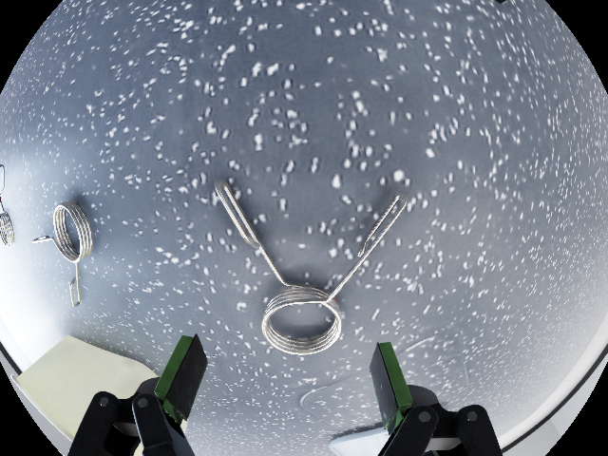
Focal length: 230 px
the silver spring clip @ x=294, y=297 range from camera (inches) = 5.7
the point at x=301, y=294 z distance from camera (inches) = 5.8
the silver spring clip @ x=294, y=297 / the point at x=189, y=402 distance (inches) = 3.6
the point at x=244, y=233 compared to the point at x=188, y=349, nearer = point at x=188, y=349
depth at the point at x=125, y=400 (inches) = 2.1
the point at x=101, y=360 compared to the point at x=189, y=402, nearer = point at x=189, y=402
